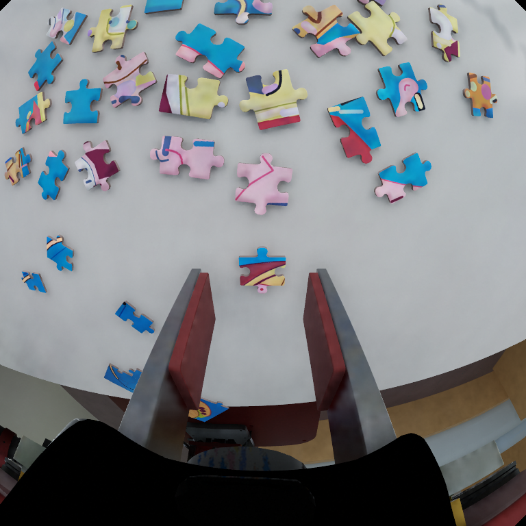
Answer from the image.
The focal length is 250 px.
lateral offset of the spot at pixel column 231, row 27 from the gripper fingers?

Estimate: 0.9 cm left.

aim check on the spot at pixel column 122, row 34, tolerance 5.1 cm

no

distance left right from fingers to the spot at pixel column 48, row 198?

Approximately 10.7 cm left.

gripper pushed 1 cm where it points... still short of the spot at pixel column 231, row 27?

yes

How far is the spot at pixel column 122, row 34 in front of your fingers, counting only the direction they point?

Something like 2.0 cm.

